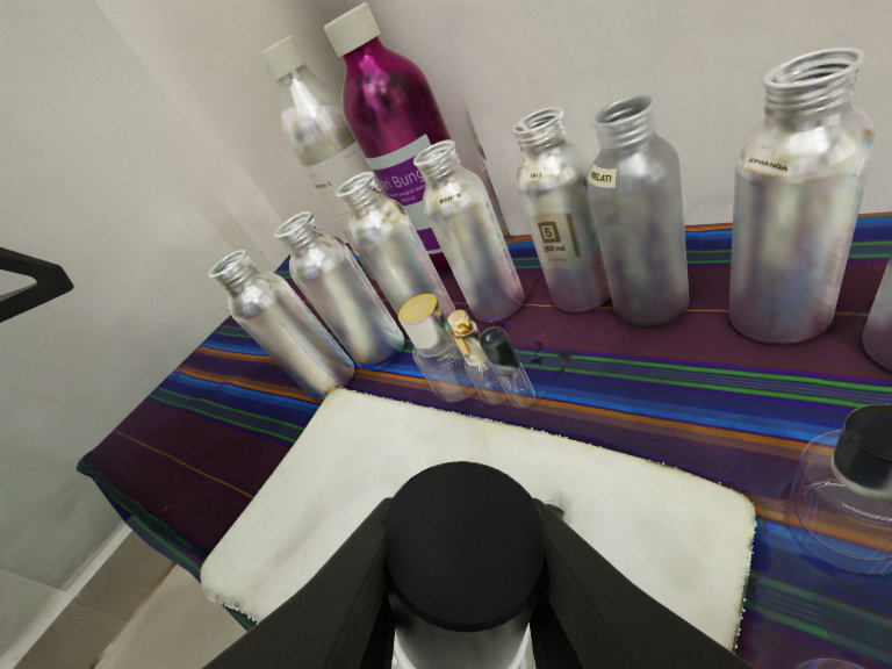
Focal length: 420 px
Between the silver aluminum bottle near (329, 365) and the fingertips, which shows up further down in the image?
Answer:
the fingertips
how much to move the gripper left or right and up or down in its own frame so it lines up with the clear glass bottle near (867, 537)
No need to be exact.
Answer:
15 cm to the right and 6 cm down
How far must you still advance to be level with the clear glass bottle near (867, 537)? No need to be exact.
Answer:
around 5 cm
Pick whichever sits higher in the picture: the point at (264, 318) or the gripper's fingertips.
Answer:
the point at (264, 318)
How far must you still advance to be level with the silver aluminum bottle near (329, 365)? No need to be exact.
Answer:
around 30 cm
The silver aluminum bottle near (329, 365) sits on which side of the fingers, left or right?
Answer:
left
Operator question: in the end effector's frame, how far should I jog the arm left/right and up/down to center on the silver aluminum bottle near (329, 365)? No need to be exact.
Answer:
11 cm to the left and 9 cm down
